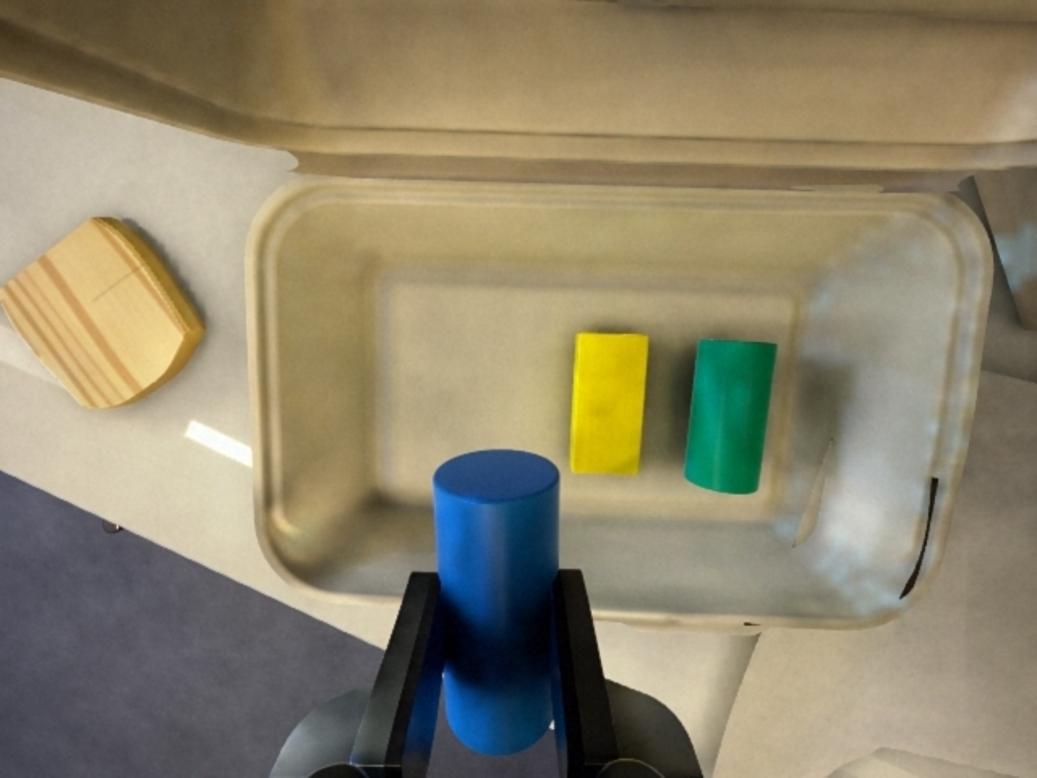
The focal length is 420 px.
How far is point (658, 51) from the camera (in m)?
0.101
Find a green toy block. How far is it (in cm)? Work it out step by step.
Pixel: (739, 420)
Edge pixels: (721, 492), (738, 340)
Apparent size = sqrt((738 - 721)^2 + (492 - 340)^2) = 153 px
Physical size ≈ 5.6 cm
Distance from the camera = focal length * physical size / apparent size = 420 * 5.6 / 153 = 15.4 cm
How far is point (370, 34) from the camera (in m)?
0.101
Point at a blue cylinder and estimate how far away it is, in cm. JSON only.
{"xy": [520, 543], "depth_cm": 8.0}
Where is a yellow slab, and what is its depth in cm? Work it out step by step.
Pixel: (621, 359)
Edge pixels: (604, 472), (612, 334)
Apparent size = sqrt((612 - 604)^2 + (472 - 334)^2) = 138 px
Physical size ≈ 5.6 cm
Distance from the camera = focal length * physical size / apparent size = 420 * 5.6 / 138 = 17.0 cm
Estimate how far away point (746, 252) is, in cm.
15.9
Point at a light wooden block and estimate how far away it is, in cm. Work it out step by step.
Pixel: (120, 342)
Edge pixels: (43, 366), (168, 269)
Apparent size = sqrt((168 - 43)^2 + (366 - 269)^2) = 158 px
Physical size ≈ 6.8 cm
Distance from the camera = focal length * physical size / apparent size = 420 * 6.8 / 158 = 18.1 cm
